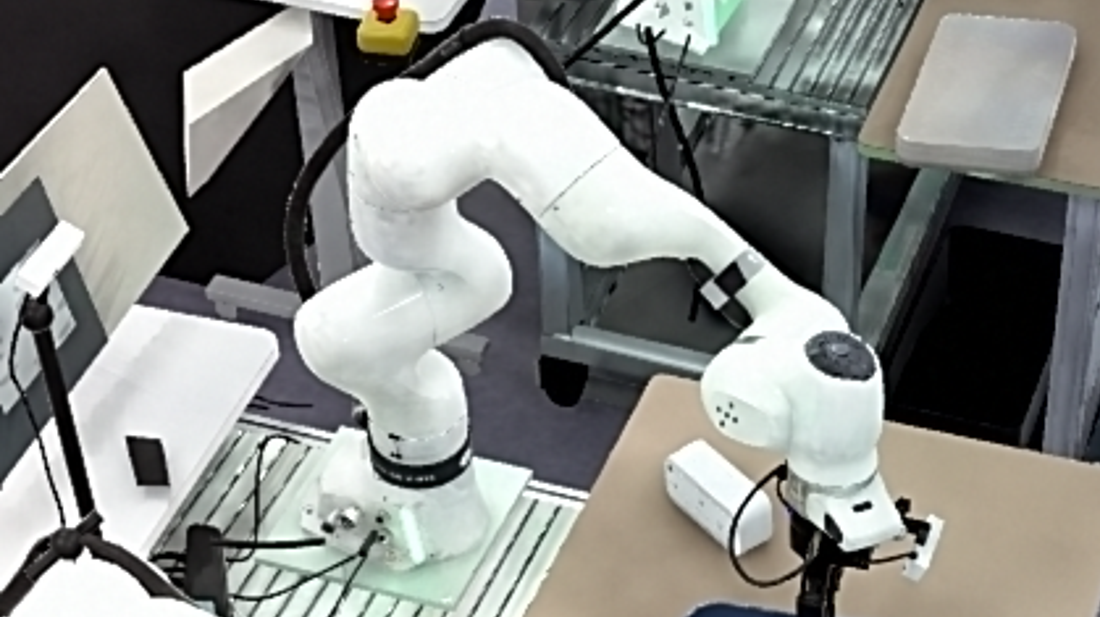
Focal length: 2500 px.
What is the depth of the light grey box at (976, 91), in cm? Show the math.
Actual size ≈ 21.4 cm
Endpoints: (919, 73), (1054, 116)
Size in pixels = √((1054 − 919)² + (116 − 73)²) = 142 px
Distance from the camera = focal length × actual size ÷ size in pixels = 2500 × 21.4 ÷ 142 = 376.8 cm
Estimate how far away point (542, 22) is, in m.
3.776
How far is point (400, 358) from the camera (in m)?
2.706
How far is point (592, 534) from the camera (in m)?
2.799
